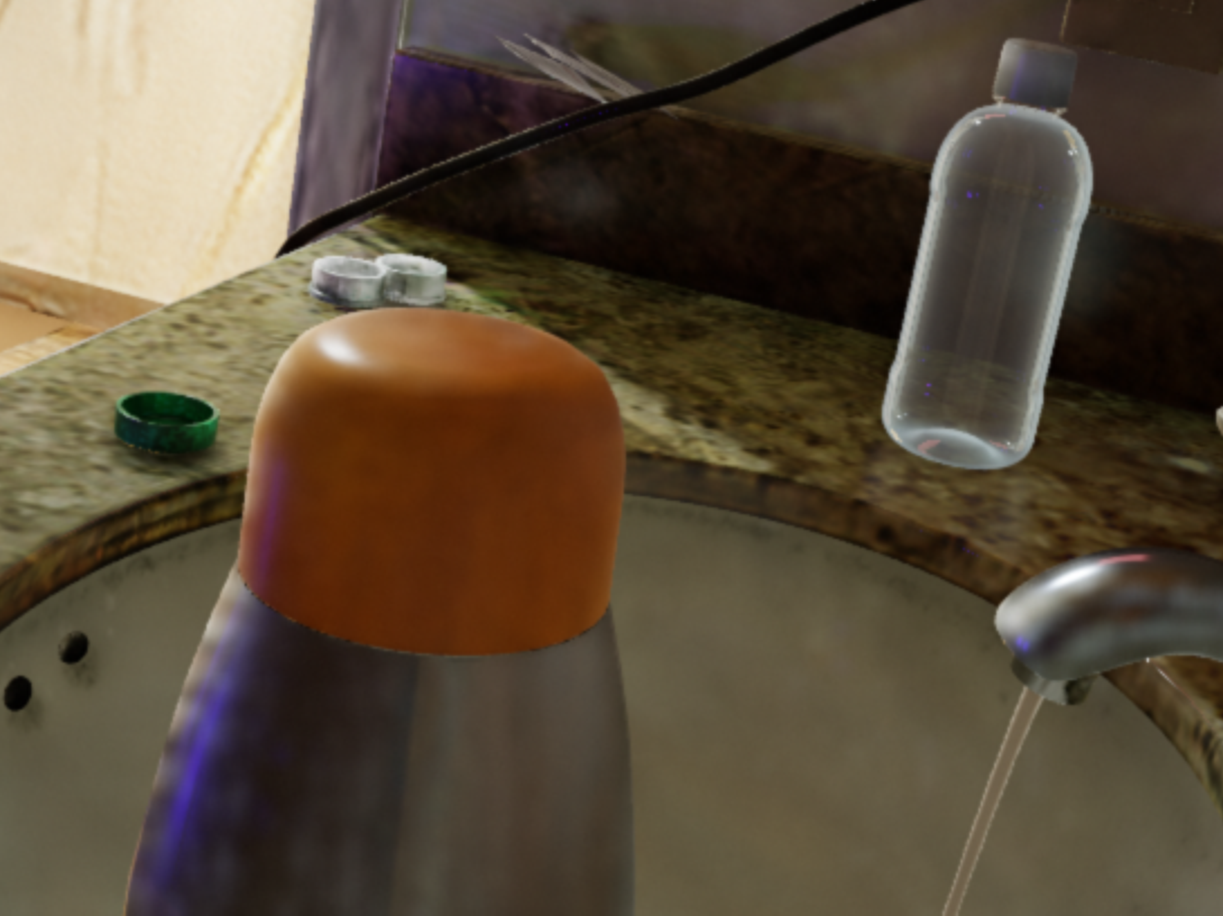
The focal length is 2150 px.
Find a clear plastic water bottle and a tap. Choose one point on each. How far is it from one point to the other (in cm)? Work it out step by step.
Clear plastic water bottle: at (997, 342), depth ≈ 80.3 cm
Tap: at (1091, 598), depth ≈ 52.2 cm
Difference in the image plane ≈ 6.9 cm
Depth difference = 80.3 − 52.2 = 28.1 cm
Straight-line distance = √(difference in the image plane² + depth difference²) = √(6.9² + 28.1²) = 28.9 cm
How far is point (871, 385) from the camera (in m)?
0.91
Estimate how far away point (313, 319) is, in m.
0.86
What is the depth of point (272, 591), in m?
0.20
